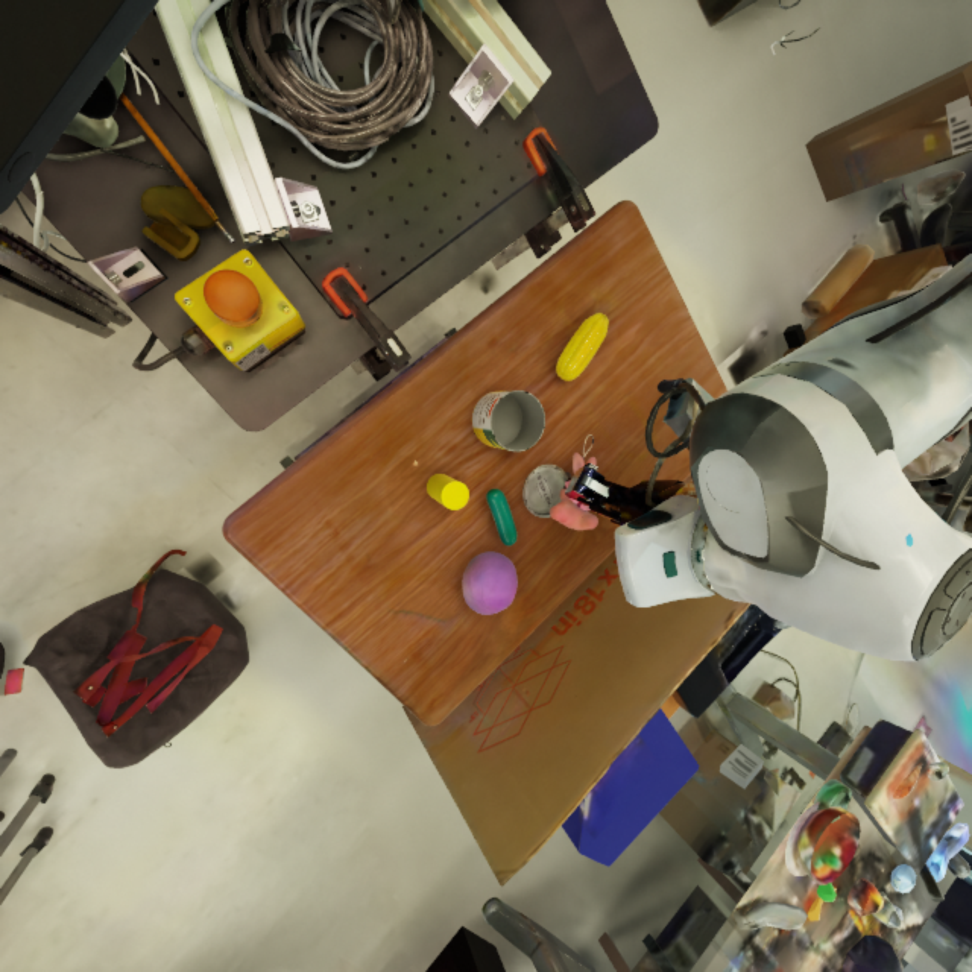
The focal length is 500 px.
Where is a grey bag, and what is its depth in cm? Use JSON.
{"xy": [134, 678], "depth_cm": 94.1}
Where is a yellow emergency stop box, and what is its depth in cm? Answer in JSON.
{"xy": [234, 298], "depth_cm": 38.2}
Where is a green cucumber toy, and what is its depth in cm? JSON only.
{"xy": [497, 508], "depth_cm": 57.5}
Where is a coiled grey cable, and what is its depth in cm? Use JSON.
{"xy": [322, 12], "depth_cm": 44.4}
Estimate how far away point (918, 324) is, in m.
0.285
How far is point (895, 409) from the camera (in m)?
0.268
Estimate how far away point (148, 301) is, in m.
0.447
